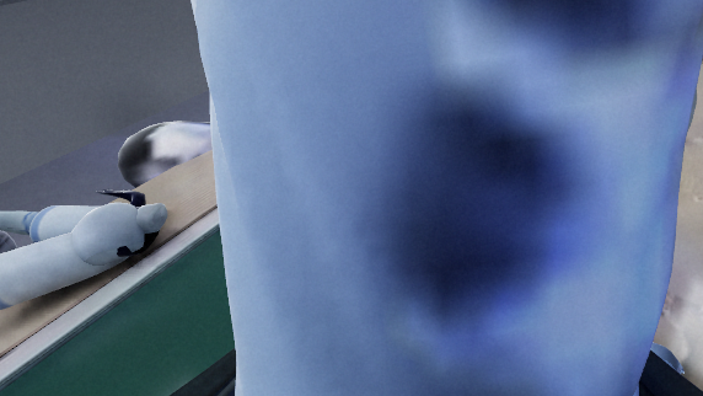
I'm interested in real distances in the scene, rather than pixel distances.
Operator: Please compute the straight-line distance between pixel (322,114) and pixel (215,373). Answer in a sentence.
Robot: The Euclidean distance from pixel (322,114) to pixel (215,373) measures 5.9 cm.
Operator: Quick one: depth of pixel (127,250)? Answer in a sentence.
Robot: From where the picture was taken, pixel (127,250) is about 61.3 cm away.
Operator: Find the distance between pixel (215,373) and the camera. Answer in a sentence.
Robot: The distance between the camera and pixel (215,373) comes out to 7.9 cm.
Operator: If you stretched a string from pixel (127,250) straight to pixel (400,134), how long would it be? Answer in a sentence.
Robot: The distance from pixel (127,250) to pixel (400,134) is 64.3 cm.
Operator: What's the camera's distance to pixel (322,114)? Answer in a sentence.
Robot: The distance between the lens and pixel (322,114) is 3.5 cm.
